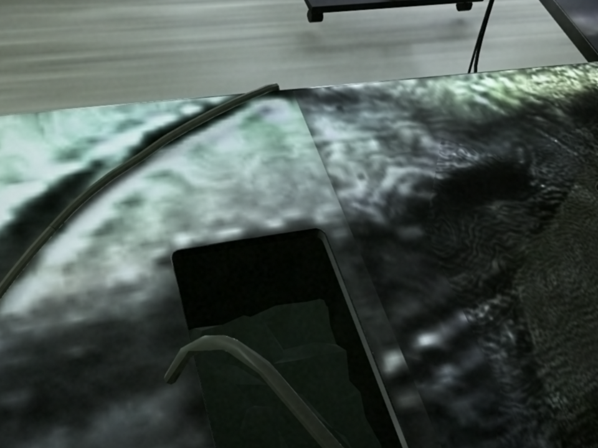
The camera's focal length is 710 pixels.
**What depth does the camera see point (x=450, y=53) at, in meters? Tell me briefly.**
I'd say 2.26 m.

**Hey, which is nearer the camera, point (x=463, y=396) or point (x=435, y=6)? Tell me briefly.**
Point (x=463, y=396) is closer.

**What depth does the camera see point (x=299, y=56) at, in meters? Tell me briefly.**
2.14 m, roughly.

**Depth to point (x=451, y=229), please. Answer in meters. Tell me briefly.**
Looks like 0.68 m.

